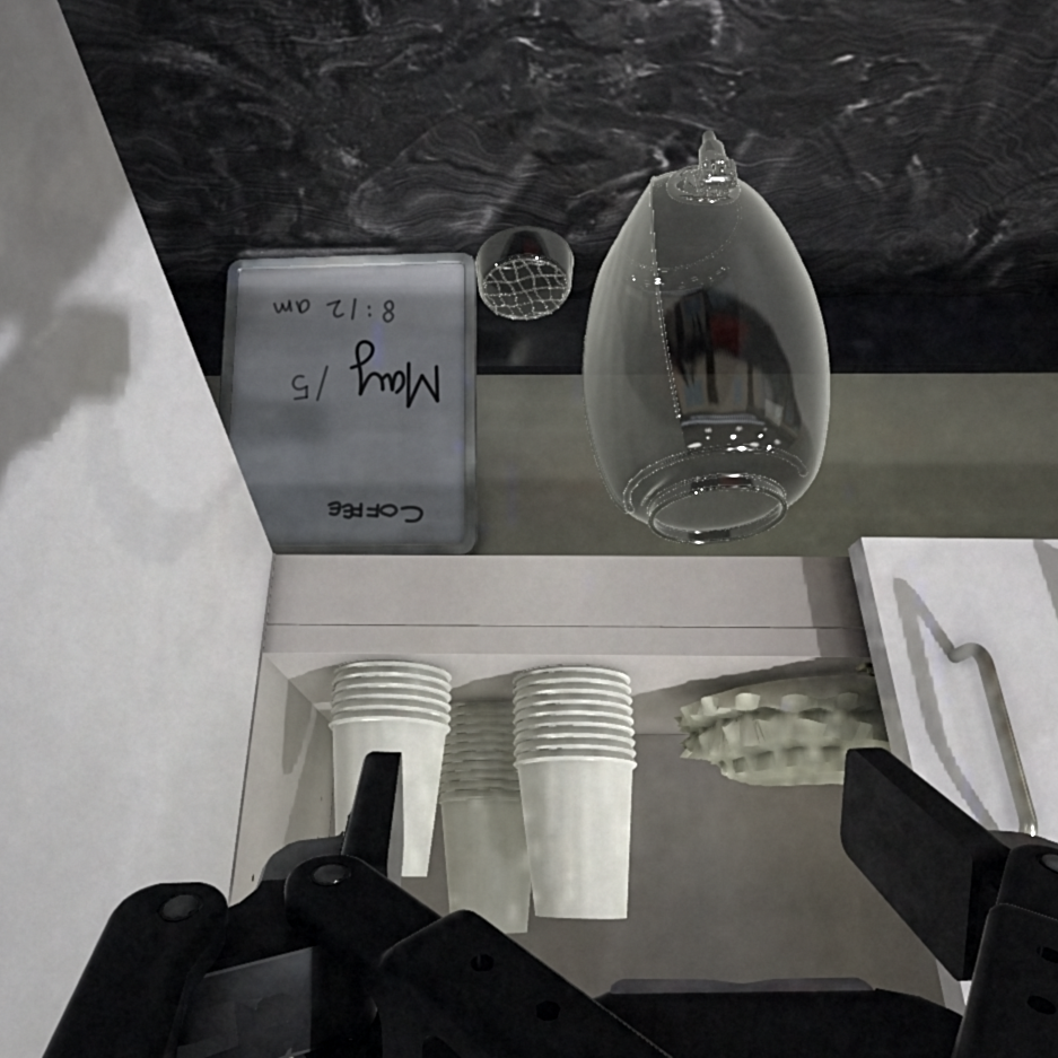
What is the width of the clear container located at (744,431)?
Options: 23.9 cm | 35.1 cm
23.9 cm
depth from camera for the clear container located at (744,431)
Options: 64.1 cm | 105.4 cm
64.1 cm
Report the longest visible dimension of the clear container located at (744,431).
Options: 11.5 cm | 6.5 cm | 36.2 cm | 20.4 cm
36.2 cm
